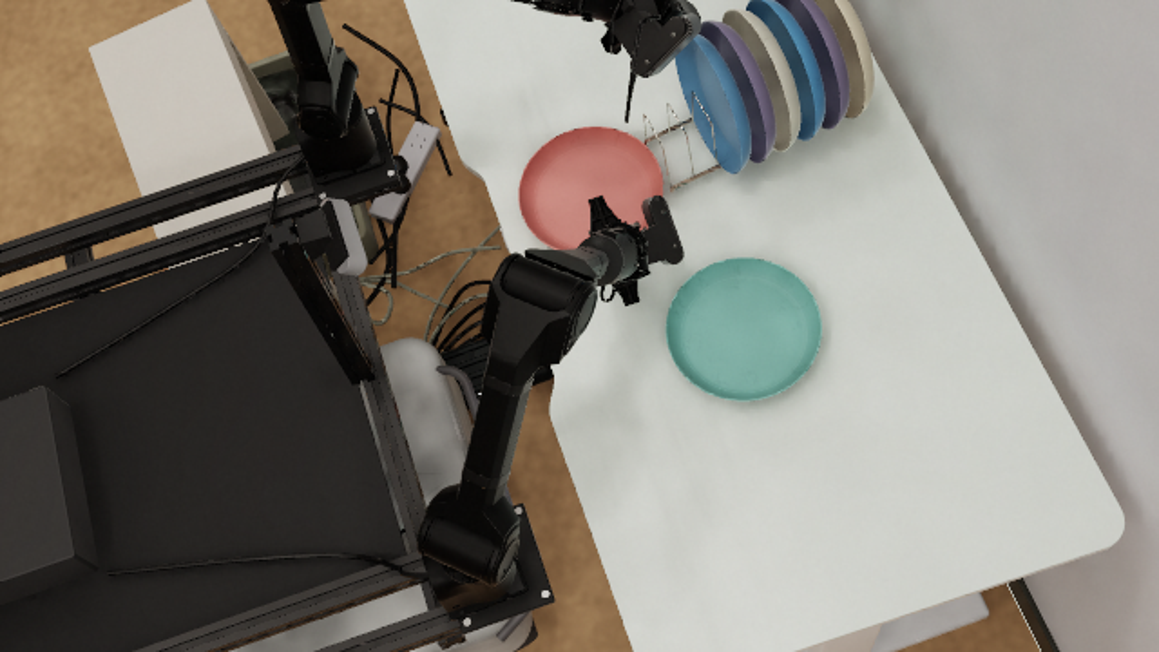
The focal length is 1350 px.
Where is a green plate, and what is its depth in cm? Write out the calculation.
Location: (710, 337)
Opposite edges: (691, 382), (796, 277)
Size in the image = √((796 - 691)² + (382 - 277)²) = 148 px
Physical size ≈ 19.5 cm
Distance = focal length · physical size / size in the image = 1350 · 19.5 / 148 = 177.9 cm
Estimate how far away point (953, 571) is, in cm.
161.2
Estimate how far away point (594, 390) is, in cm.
175.9
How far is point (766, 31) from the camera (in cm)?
170.5
